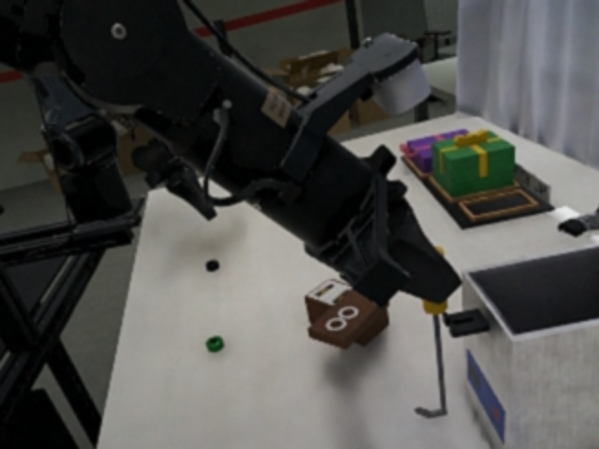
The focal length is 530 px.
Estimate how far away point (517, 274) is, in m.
0.388
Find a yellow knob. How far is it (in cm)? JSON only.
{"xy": [442, 309], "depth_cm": 34.8}
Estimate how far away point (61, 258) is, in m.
0.871
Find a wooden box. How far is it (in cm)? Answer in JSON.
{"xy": [353, 311], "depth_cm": 49.9}
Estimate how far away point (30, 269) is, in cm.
85.7
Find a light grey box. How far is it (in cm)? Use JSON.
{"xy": [574, 340], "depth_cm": 32.0}
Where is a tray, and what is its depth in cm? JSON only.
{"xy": [484, 208], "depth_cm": 71.9}
